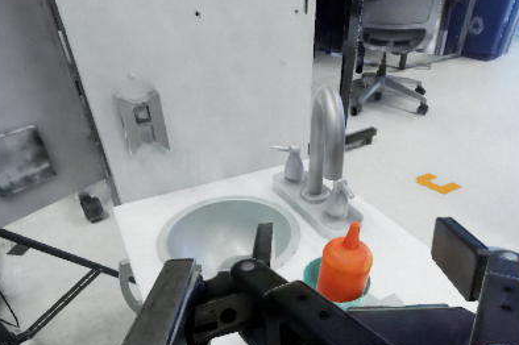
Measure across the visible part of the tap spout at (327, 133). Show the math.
Physical size ≈ 8.9 cm
Edges: (325, 178), (330, 85)
Size in pixels = √((330 - 325)² + (178 - 85)²) = 93 px
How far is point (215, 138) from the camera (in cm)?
48.1
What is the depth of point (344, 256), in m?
0.228
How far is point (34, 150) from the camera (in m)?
0.539
